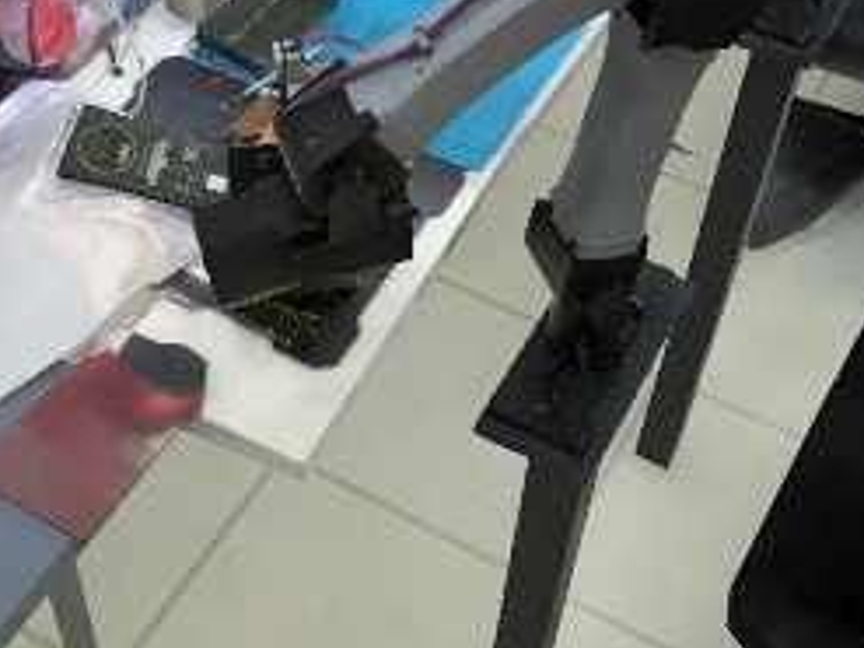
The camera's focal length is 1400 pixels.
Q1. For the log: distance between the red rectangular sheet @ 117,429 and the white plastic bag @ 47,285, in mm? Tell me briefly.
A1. The distance is about 144 millimetres.

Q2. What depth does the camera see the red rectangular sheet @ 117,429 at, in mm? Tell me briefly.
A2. The red rectangular sheet @ 117,429 sits about 1095 millimetres away.

